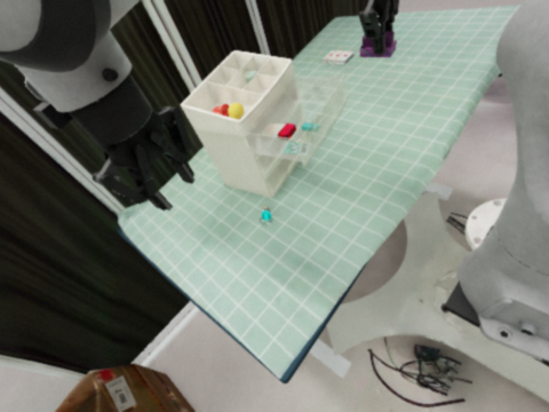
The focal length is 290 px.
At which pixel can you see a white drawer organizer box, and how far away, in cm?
[272,165], 65.6 cm

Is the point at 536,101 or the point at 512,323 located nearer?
the point at 536,101

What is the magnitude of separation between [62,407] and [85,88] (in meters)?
1.232

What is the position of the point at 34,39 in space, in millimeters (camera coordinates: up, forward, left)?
(80, 127, 116)

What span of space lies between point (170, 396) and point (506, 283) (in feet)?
3.675

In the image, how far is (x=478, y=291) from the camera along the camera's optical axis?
43.6cm

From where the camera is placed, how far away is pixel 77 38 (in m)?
0.137

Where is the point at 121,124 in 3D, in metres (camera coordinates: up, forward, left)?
(0.084, 0.279, 0.159)

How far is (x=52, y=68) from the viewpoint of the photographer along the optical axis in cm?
15.1

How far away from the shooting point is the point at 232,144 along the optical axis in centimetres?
60.2

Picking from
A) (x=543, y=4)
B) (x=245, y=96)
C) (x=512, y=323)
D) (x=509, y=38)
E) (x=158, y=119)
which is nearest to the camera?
(x=543, y=4)

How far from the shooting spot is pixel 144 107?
297mm

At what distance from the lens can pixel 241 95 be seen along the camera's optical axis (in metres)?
0.600

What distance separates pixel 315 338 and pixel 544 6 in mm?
469

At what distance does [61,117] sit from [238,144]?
33.3 centimetres

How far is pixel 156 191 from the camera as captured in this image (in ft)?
1.180

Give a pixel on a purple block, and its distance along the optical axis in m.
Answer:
[367, 45], 0.616 m

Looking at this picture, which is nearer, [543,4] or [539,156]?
[543,4]

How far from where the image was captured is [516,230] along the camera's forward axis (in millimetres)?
335
